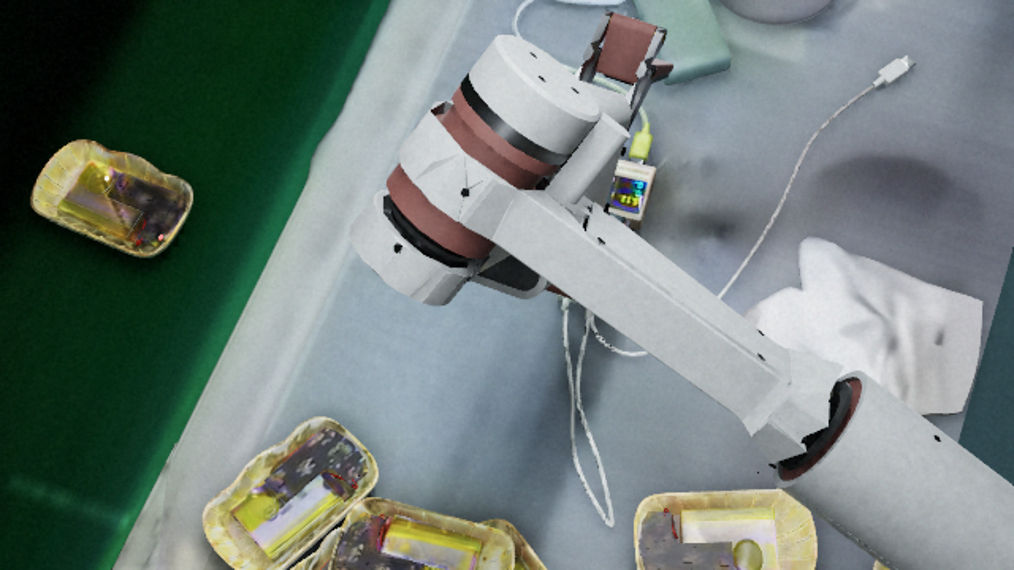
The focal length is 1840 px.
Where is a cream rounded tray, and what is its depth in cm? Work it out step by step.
Position in the image: (266, 505)
Edges: (221, 557), (354, 438)
Apparent span = sqrt((354 - 221)^2 + (557 - 438)^2) = 178 px
True span ≈ 9.8 cm
Depth = focal length * true span / apparent span = 1840 * 9.8 / 178 = 101.3 cm
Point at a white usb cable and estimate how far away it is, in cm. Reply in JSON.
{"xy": [636, 154], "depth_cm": 111.7}
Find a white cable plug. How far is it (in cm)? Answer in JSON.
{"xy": [889, 72], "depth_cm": 113.9}
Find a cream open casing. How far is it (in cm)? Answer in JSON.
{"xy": [140, 203], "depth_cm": 112.0}
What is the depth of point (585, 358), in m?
1.07
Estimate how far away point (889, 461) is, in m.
0.66
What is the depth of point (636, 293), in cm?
65.1
